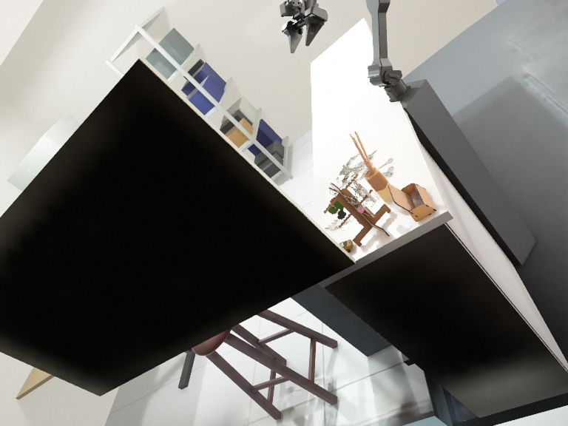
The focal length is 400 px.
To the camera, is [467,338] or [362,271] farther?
[467,338]

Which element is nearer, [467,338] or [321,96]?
[467,338]

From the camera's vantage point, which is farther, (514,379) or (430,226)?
(514,379)

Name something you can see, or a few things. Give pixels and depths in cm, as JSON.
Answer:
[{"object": "wooden keychain stand", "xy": [353, 211], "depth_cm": 105.4}, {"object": "reed diffuser bottle", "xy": [381, 191], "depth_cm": 110.7}, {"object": "stool", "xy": [275, 365], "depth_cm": 176.7}, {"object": "rectangular panel", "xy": [194, 257], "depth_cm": 105.3}, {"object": "small wooden box", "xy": [404, 197], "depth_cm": 102.6}]

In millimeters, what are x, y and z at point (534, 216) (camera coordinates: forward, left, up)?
(1959, -1225, -16)

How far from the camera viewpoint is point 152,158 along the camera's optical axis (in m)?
0.866

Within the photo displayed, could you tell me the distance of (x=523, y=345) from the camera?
1.273 meters

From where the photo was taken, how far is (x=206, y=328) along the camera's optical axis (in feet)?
4.107

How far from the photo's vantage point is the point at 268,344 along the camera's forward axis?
98.61 inches

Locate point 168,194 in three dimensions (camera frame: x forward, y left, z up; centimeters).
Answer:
(92.7, 26.6, 4.2)

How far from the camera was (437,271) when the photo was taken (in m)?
1.083

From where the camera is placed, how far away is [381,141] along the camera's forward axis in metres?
1.365

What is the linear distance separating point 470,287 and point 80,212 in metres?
1.044

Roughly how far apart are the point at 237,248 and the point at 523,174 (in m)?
1.832

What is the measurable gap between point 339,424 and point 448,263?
111.8 cm

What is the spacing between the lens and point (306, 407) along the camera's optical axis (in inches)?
78.36

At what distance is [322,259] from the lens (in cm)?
104.1

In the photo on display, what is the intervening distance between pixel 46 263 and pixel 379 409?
1.415m
